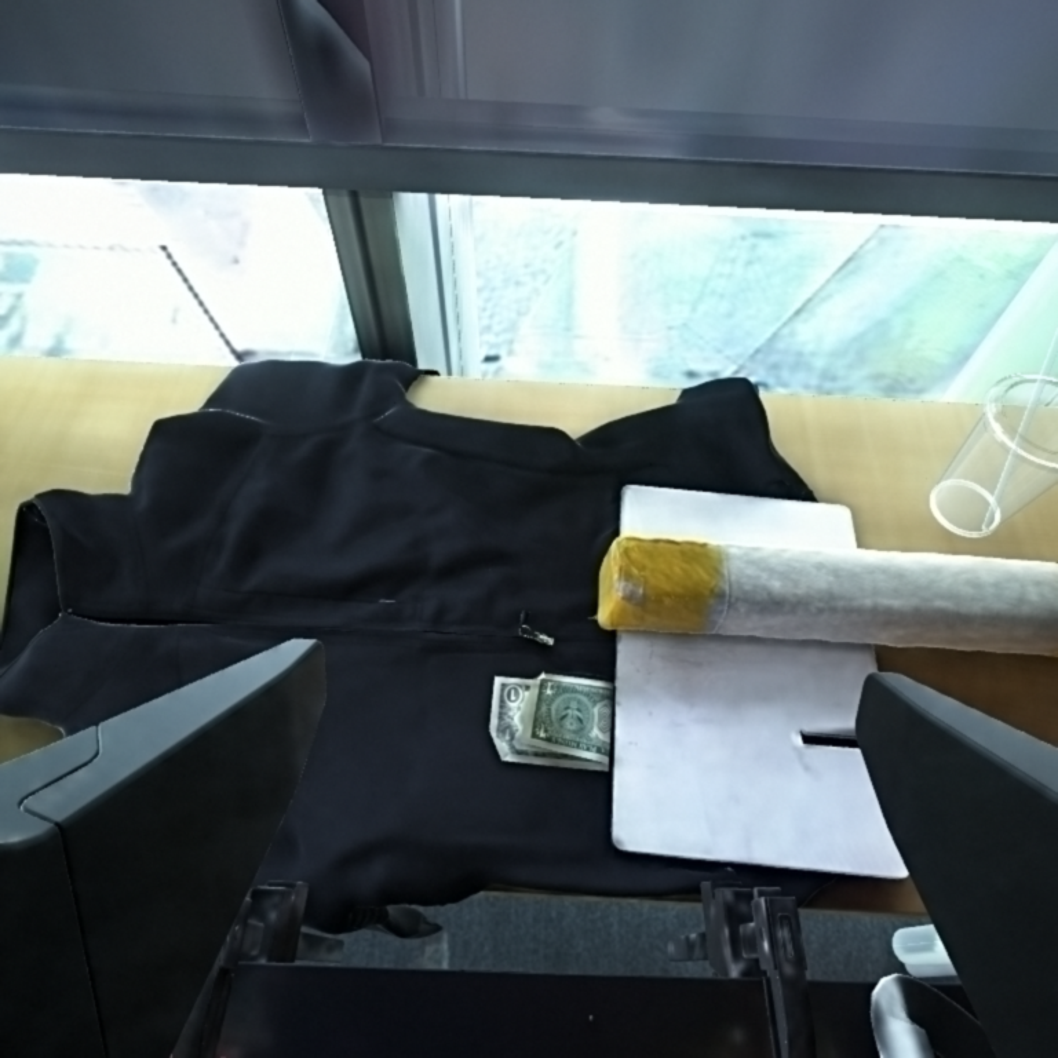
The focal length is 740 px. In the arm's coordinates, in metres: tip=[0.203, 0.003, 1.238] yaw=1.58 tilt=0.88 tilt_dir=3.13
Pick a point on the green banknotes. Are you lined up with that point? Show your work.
Green banknotes: pixel (544, 718)
Spot straight below the gripper: (519, 952)
Offset right in the image ≈ 0.004 m
Offset up in the image ≈ 0.125 m
Image right, in the arm's axes = (cos(yaw), sin(yaw)) = (cos(1.58), sin(1.58)) = (-0.009, 1.000)
Image up, in the arm's axes = (-sin(yaw), cos(yaw)) = (-1.000, -0.009)
Move = offset right · image right + offset up · image up = 0.004 · (-0.009, 1.000) + 0.125 · (-1.000, -0.009) = (-0.125, 0.003) m
Goal = tip + move = (0.203, 0.003) + (-0.125, 0.003) = (0.078, 0.006) m
Length of the move = √((-0.125)² + 0.003²) = 0.125 m
Lined up (within 0.02 m)? 0.125 ≥ 0.02, so no
